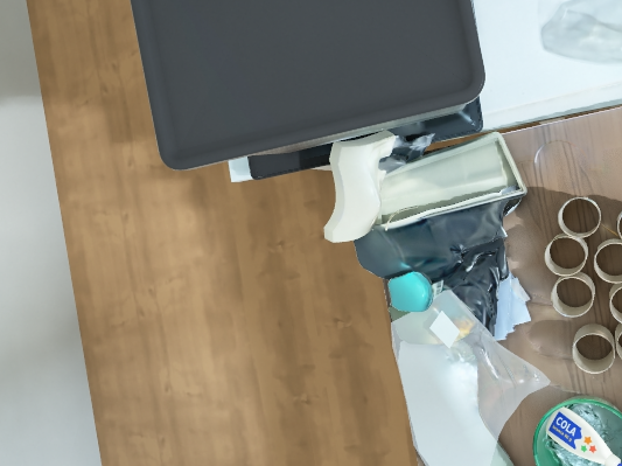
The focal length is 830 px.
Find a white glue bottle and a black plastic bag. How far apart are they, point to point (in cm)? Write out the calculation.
White glue bottle: at (568, 424), depth ≈ 131.0 cm
Black plastic bag: at (461, 249), depth ≈ 134.1 cm
Difference in the image plane ≈ 32.0 cm
Depth difference = 134.1 − 131.0 = 3.1 cm
Distance = √(difference in the image plane² + depth difference²) = √(32.0² + 3.1²) = 32.1 cm
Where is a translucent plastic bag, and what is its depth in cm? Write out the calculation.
Position in the image: (462, 408)
Edge pixels: (403, 392), (532, 364)
Apparent size = √((532 − 403)² + (392 − 364)²) = 132 px
Actual size ≈ 21.6 cm
Depth = focal length × actual size ÷ apparent size = 830 × 21.6 ÷ 132 = 135.8 cm
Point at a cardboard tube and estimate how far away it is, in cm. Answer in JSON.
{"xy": [580, 359], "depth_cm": 131.3}
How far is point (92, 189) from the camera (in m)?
2.526
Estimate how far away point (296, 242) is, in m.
2.304
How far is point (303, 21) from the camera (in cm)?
110.6
